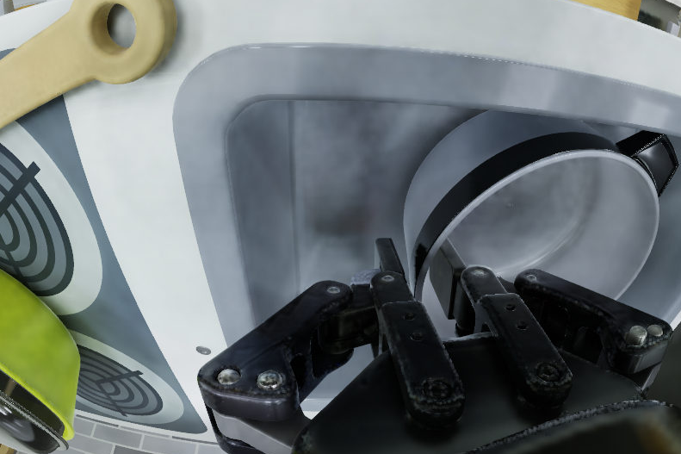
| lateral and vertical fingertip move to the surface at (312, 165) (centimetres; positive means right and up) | (-4.5, 3.6) |
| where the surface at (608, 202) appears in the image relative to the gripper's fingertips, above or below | above |
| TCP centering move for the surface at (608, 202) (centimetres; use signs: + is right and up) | (11.6, 2.2) |
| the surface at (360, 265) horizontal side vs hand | left |
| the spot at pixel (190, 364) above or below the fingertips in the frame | below |
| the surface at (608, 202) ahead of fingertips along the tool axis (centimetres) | 1.1 |
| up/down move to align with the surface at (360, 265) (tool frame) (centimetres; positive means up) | -2.7 |
